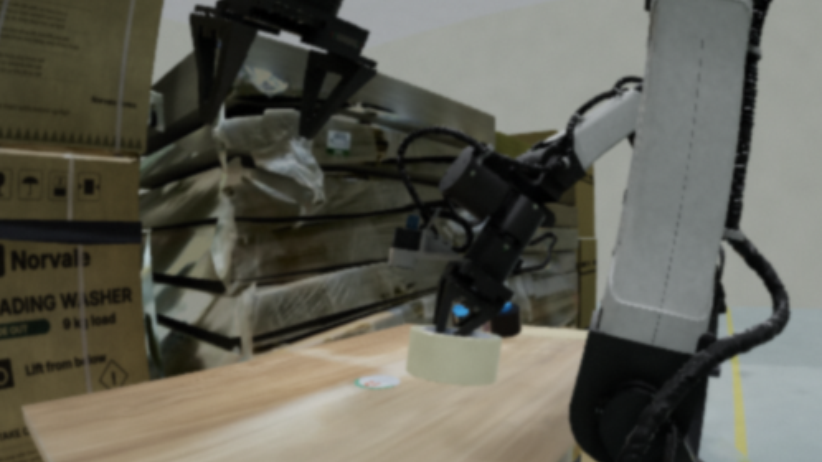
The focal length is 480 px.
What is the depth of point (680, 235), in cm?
21.0
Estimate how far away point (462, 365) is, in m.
0.475
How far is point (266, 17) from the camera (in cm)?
30.6
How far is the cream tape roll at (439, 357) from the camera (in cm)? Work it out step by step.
Physical size ≈ 9.6 cm
Edge pixels: (408, 350), (498, 361)
Size in pixels = √((498 − 408)² + (361 − 350)²) = 91 px
Distance from the camera = focal length × physical size ÷ size in pixels = 480 × 9.6 ÷ 91 = 50.6 cm
